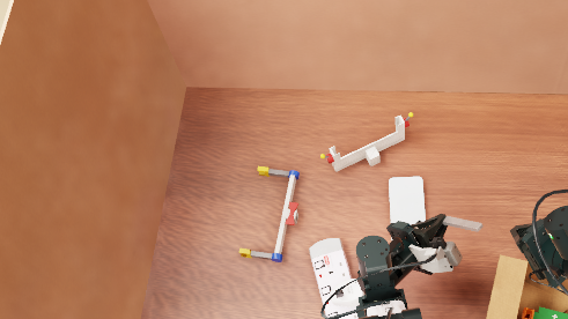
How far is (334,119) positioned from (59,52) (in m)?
0.75

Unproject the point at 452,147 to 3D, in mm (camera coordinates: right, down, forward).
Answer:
(353, -25, 1830)

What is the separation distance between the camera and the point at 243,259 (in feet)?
5.85

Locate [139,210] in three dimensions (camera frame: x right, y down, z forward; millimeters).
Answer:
(-284, 101, 1706)

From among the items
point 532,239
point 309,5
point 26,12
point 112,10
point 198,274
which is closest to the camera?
point 26,12

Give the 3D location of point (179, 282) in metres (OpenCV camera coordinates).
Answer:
(-0.213, 0.252, 1.779)

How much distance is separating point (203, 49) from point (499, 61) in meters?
0.60

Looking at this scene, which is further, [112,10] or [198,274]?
[198,274]

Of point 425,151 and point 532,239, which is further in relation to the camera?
point 425,151

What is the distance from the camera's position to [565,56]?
1.72 m

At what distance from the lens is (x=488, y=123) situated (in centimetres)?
184.3

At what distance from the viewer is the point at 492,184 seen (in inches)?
70.25

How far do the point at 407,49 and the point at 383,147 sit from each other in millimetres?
219

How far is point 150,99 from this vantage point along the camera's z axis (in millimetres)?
1733

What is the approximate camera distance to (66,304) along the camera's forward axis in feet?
4.54

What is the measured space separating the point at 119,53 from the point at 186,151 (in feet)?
1.33

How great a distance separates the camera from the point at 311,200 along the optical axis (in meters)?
1.82

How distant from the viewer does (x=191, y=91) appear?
1968 mm

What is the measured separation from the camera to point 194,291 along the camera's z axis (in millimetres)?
1766

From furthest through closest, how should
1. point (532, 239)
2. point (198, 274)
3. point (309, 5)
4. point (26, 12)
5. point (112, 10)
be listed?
1. point (198, 274)
2. point (309, 5)
3. point (112, 10)
4. point (532, 239)
5. point (26, 12)

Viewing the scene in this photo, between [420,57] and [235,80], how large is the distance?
1.366 feet

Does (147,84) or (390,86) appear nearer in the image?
(147,84)

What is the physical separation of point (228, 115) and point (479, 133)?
0.54 meters
